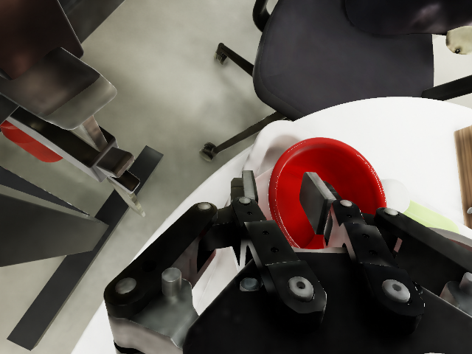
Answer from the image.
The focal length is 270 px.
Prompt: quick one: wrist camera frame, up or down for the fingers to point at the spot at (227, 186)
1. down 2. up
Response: 1

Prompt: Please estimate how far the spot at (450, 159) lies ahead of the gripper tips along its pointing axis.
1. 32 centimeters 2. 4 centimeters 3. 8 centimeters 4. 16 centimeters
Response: 4

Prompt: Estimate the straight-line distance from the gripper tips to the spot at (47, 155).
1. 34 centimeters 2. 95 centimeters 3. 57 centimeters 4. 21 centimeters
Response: 4

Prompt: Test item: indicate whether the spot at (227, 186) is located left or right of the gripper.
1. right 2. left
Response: 2

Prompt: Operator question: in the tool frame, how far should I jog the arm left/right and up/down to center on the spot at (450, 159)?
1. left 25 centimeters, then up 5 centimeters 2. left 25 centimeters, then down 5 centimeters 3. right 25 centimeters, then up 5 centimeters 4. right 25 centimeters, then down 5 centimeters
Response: 4

